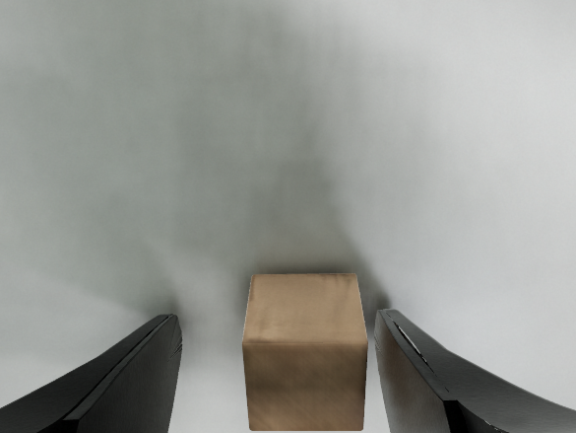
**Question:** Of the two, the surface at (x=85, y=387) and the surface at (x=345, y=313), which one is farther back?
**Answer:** surface at (x=345, y=313)

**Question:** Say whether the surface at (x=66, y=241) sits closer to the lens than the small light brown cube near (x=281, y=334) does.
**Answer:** No.

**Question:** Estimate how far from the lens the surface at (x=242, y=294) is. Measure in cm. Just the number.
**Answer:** 15.1

